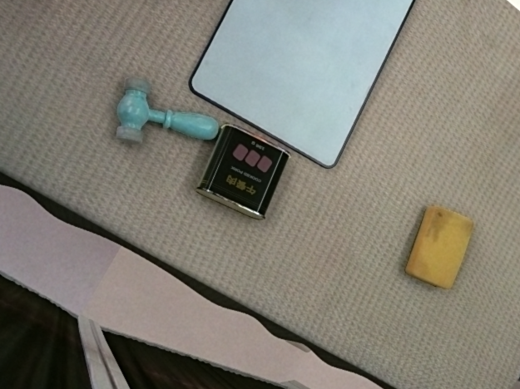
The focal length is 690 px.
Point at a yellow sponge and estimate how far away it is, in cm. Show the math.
Pixel: (443, 233)
Edge pixels: (427, 283), (451, 211)
Size in pixels = √((451 − 427)² + (283 − 211)²) = 76 px
True size ≈ 10.9 cm
Depth = focal length × true size ÷ size in pixels = 690 × 10.9 ÷ 76 = 99.0 cm
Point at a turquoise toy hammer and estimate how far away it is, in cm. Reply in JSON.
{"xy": [132, 114], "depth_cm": 83.2}
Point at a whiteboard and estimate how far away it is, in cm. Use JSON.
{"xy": [323, 71], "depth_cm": 94.8}
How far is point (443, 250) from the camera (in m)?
0.984
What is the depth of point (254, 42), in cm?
91.4
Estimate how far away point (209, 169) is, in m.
0.861
